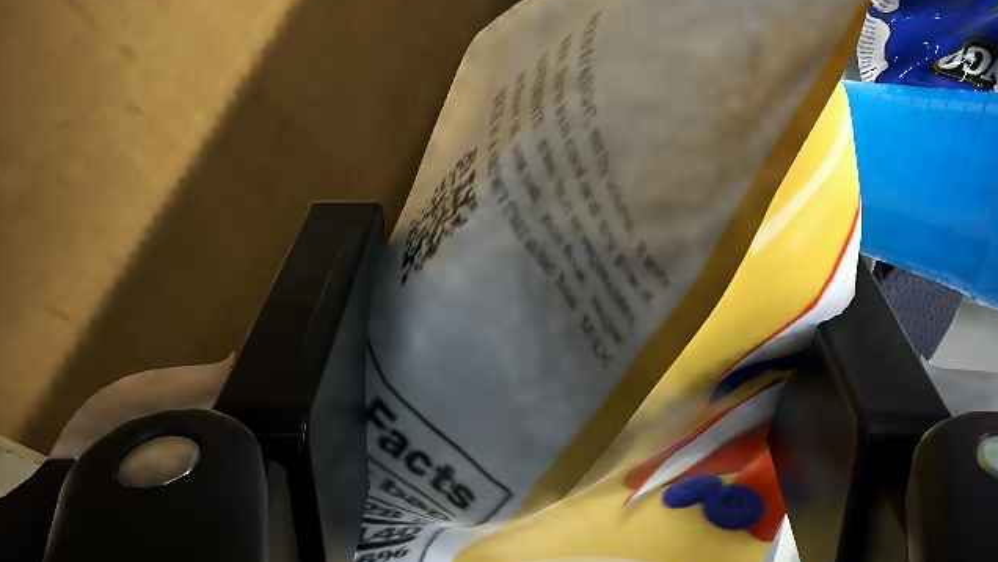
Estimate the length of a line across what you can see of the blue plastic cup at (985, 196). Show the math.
True size ≈ 7.6 cm
Edges: (982, 304), (989, 92)
Apparent size = √((989 − 982)² + (304 − 92)²) = 212 px
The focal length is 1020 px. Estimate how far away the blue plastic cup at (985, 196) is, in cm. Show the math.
Depth = focal length × true size / apparent size = 1020 × 7.6 / 212 = 36.6 cm
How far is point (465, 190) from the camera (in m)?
0.090
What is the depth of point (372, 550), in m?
0.102
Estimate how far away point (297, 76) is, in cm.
38.0
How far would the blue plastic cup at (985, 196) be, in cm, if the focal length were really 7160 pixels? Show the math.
Depth = focal length × true size / apparent size = 7160 × 7.6 / 212 = 256.7 cm
